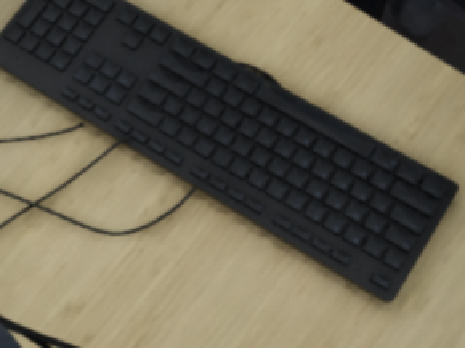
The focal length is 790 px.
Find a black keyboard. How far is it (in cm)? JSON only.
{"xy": [181, 82], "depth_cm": 74.3}
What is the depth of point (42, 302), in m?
0.714
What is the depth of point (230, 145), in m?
0.721
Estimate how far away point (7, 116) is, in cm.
77.5
